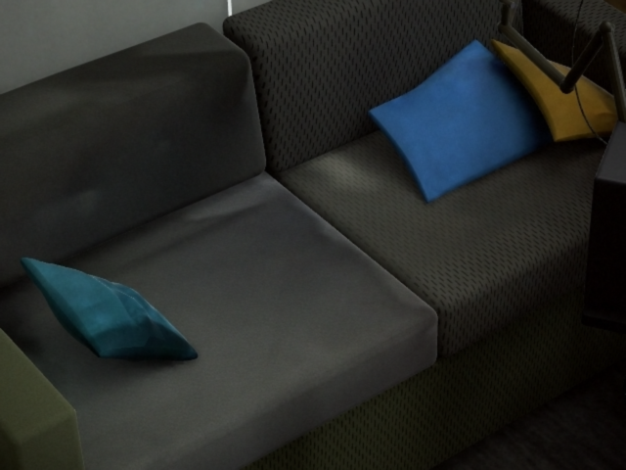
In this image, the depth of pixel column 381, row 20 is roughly 11.7 feet.
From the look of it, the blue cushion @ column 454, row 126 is 11.7 feet from the camera.
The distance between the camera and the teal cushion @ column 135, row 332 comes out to 10.1 feet.
